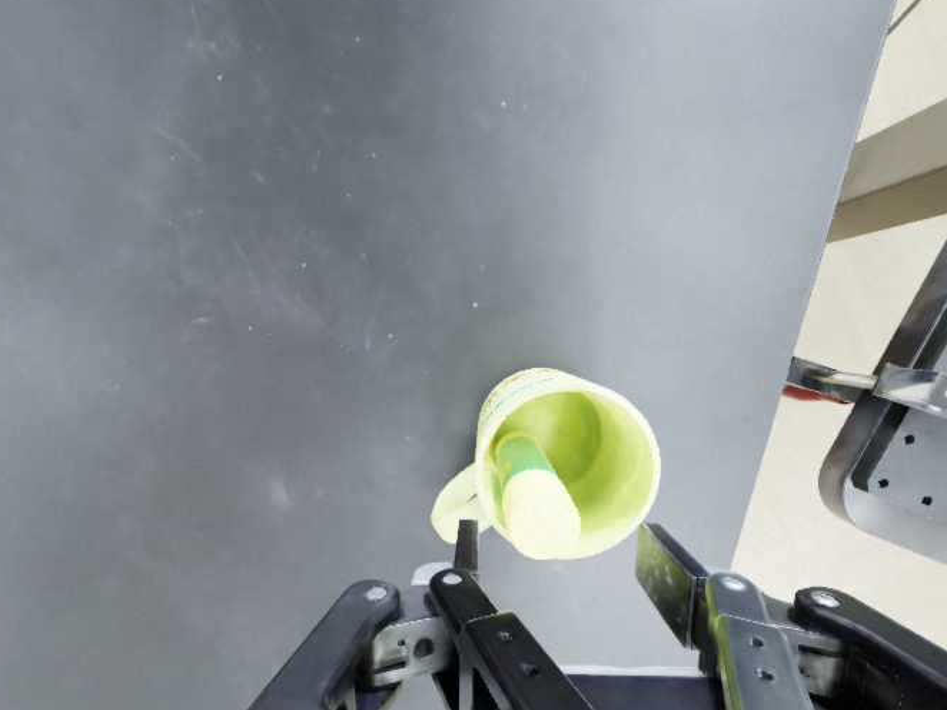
Operator: Can you tell me the distance from the gripper's fingers to the glue stick at pixel (x=527, y=453) in metres? Answer in JSON.
Robot: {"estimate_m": 0.077}
Operator: Please tell me how far I should go up or down in the gripper frame to center on the spot at (x=640, y=78). (in metres) Answer in JSON. Use signs: + is up.
Robot: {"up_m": 0.227}
Operator: How distant is the spot at (x=926, y=372) from the gripper fingertips in metres? Answer in JSON.
Robot: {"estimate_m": 0.233}
Operator: I'm trying to aim at the spot at (x=283, y=374) — tell me the sideways and up/down shift. (in metres) Answer in JSON. Positive means right and up.
Robot: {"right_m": -0.159, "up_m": 0.049}
Operator: Relative to my fingertips, how far to the side is the spot at (x=640, y=78) in metres? Answer in JSON. Count right as positive.
Robot: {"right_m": 0.069}
Operator: how far till the fingertips are even with the spot at (x=640, y=78)
(in metres) Answer in JSON.
Robot: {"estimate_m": 0.138}
